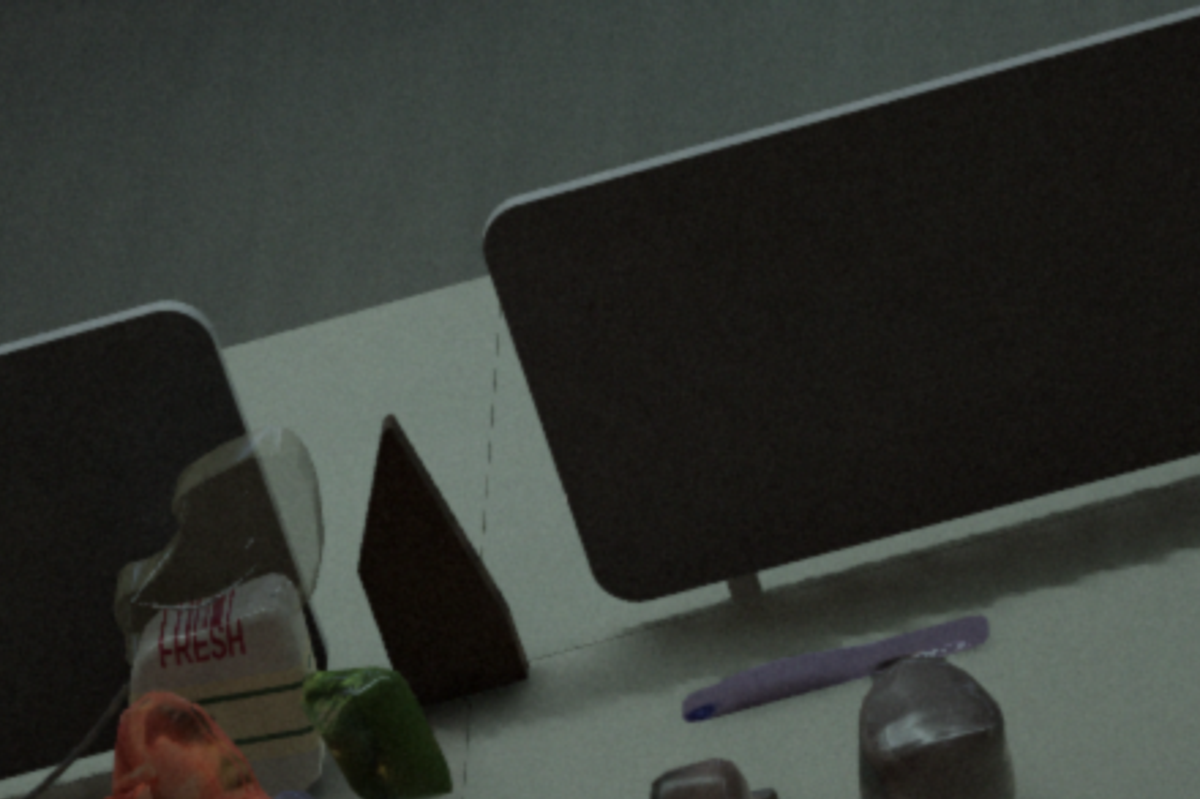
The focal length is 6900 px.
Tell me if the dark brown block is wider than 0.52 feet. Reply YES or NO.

NO.

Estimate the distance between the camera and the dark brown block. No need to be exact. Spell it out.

Sixteen feet.

